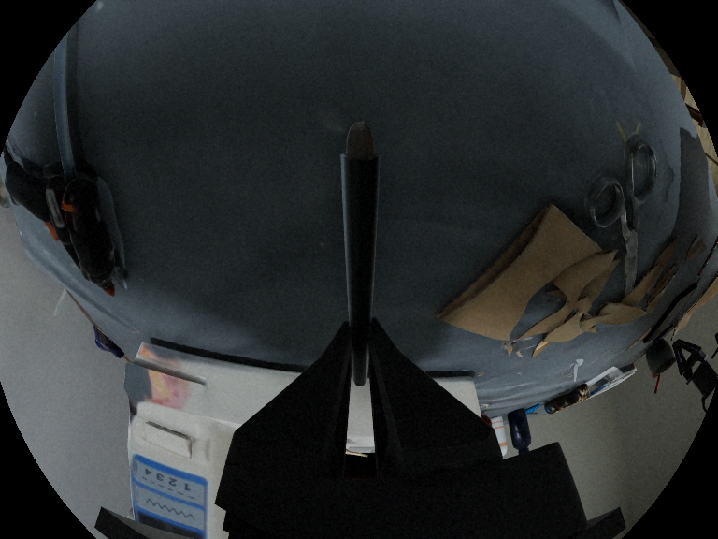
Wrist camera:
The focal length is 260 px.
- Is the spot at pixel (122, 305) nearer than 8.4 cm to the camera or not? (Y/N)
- N
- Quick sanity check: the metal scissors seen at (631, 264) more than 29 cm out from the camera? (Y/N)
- N
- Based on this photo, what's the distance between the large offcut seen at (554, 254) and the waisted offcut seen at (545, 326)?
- About 11.1 cm, straight-line.
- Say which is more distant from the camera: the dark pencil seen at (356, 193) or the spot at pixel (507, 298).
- I'd go with the spot at pixel (507, 298).
